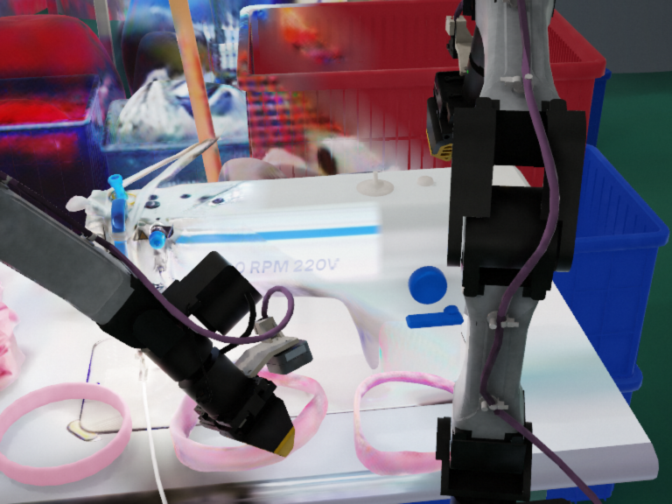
Relative to the camera, the pink ring at pixel (383,462) sits at a depth of 1004 mm.
Relative to the camera, the blue dial at pixel (431,283) sits at a depth of 1058 mm.
Relative to the camera, the thin white cord at pixel (153,451) sits at a depth of 1048 mm.
Relative to the camera, the spot at (211,198) sits at a depth of 1067 mm.
Relative to the camera, the spot at (311,424) sits at a depth of 1057 mm.
